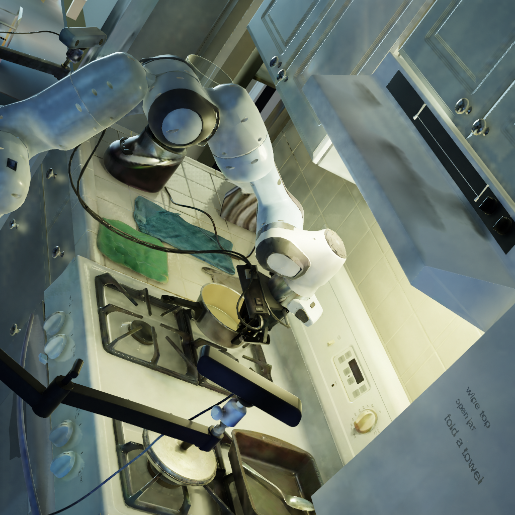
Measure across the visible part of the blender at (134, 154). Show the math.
True size ≈ 18.4 cm
Edges: (112, 142), (171, 176)
Size in pixels = √((171 - 112)² + (176 - 142)²) = 68 px
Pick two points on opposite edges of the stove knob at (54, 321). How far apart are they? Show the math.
True size ≈ 5.7 cm
Edges: (45, 331), (64, 312)
Size in pixels = √((64 - 45)² + (331 - 312)²) = 27 px
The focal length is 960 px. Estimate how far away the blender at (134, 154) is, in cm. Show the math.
Distance from the camera = focal length · true size / size in pixels = 960 · 18.4 / 68 = 259.8 cm
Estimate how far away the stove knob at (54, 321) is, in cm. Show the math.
Distance from the camera = focal length · true size / size in pixels = 960 · 5.7 / 27 = 202.7 cm
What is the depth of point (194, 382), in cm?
206.7
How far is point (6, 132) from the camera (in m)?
1.657
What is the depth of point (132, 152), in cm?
258.7
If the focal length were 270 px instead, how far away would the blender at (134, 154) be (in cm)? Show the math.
Distance from the camera = focal length · true size / size in pixels = 270 · 18.4 / 68 = 73.1 cm
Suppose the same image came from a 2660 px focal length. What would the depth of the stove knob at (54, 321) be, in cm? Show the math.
Distance from the camera = focal length · true size / size in pixels = 2660 · 5.7 / 27 = 561.6 cm
